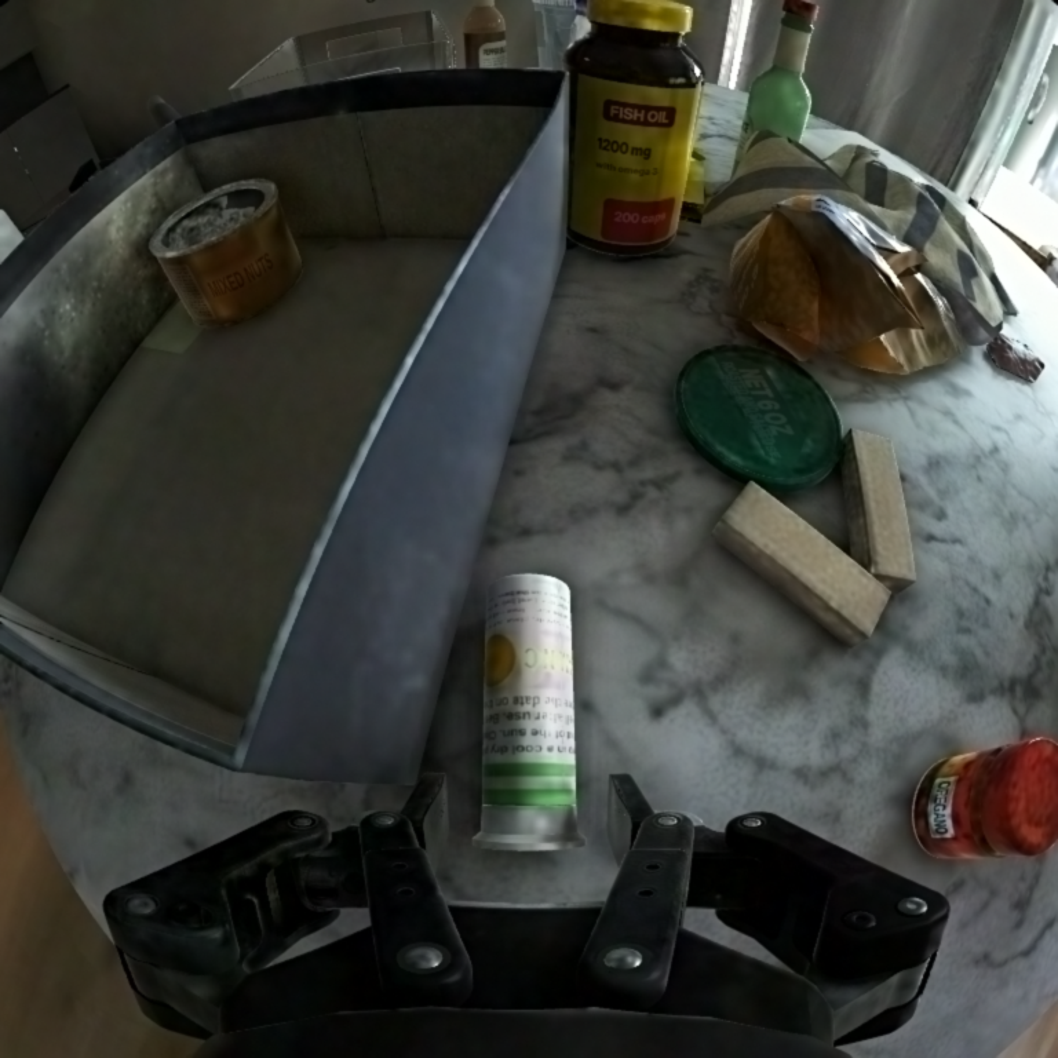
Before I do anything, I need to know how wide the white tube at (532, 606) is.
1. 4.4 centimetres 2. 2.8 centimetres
2

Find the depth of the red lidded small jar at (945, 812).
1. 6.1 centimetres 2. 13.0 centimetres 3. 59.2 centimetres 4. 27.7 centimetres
2

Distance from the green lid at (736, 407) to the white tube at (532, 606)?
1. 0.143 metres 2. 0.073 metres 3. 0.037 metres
1

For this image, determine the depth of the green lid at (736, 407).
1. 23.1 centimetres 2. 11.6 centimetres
1

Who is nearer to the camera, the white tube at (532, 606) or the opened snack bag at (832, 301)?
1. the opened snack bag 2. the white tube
2

